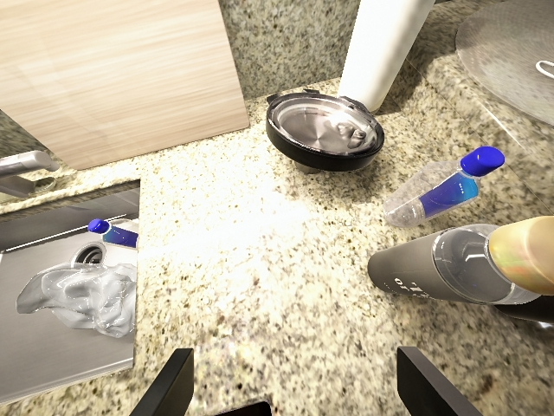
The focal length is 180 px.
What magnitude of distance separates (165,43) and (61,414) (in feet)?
2.094

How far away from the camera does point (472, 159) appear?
201 millimetres

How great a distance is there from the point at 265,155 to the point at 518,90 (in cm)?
46.0

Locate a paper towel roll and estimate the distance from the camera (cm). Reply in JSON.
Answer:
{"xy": [371, 38], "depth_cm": 31.9}

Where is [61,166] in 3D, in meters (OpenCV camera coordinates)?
(-0.563, -0.108, 0.468)

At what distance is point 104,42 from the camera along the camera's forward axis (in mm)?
313

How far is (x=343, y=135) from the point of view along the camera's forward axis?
1.290 feet

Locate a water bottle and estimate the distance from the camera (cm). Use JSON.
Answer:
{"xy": [118, 237], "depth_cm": 41.7}

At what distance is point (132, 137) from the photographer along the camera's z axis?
426 mm

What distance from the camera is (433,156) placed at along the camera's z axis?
40.4 centimetres

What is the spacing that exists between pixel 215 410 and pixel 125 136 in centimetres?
56.3

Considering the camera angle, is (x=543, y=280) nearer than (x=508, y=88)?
Yes

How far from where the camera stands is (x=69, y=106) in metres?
0.362

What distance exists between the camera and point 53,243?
22.53 inches

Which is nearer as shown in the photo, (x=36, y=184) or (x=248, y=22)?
(x=248, y=22)

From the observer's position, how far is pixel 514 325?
28.0cm

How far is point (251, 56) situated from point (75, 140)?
44.8 centimetres

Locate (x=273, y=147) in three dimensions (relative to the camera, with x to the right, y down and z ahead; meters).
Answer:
(-0.010, -0.150, 0.444)

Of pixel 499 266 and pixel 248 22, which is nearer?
pixel 499 266
